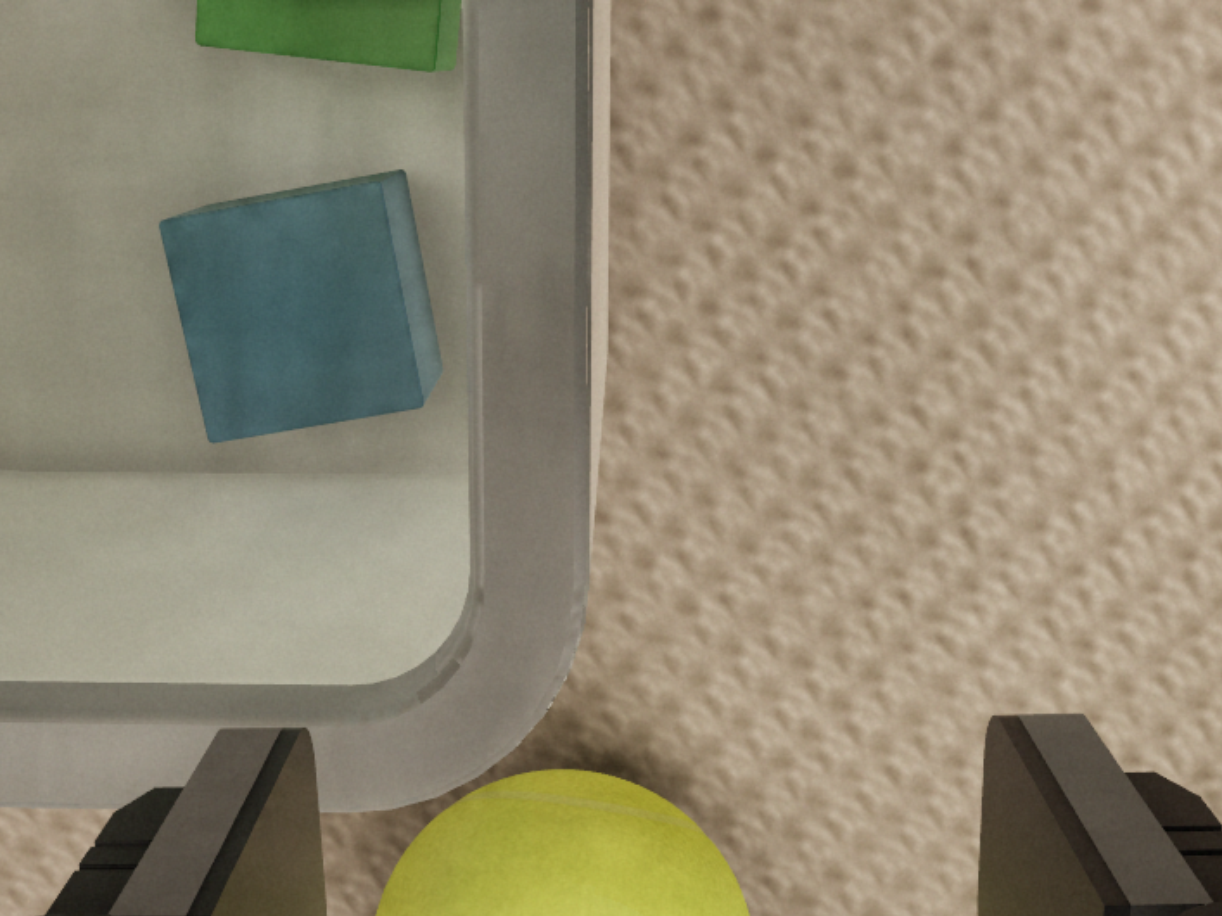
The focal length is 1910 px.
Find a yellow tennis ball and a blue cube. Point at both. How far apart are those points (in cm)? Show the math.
Yellow tennis ball: at (541, 913), depth ≈ 30.4 cm
Blue cube: at (275, 327), depth ≈ 29.7 cm
Gap in the image plane ≈ 10.1 cm
Depth gap = 30.4 - 29.7 = 0.7 cm
Total distance = √(gap in the image plane² + depth gap²) = √(10.1² + 0.7²) = 10.1 cm
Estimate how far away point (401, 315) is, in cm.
29.6
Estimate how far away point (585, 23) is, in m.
0.168
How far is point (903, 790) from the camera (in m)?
0.358
